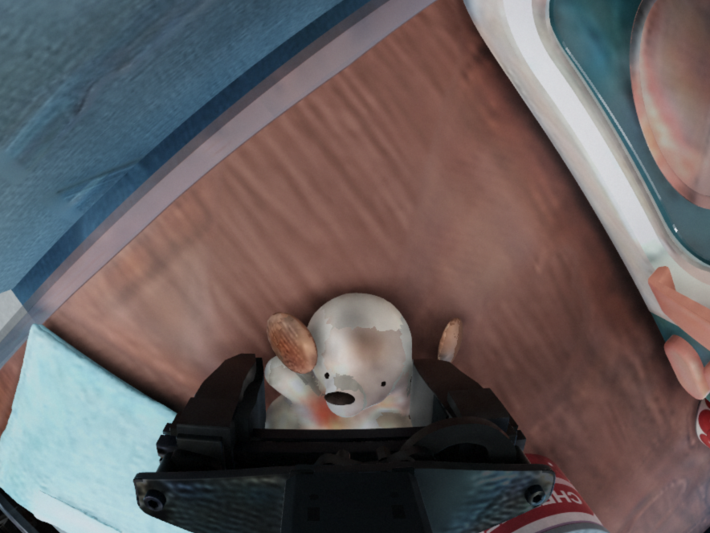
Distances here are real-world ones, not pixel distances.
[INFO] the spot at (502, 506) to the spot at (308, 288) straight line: 0.099 m
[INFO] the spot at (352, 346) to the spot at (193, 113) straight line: 0.301 m
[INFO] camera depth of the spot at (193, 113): 0.360 m
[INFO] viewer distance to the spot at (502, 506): 0.100 m
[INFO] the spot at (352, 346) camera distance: 0.140 m
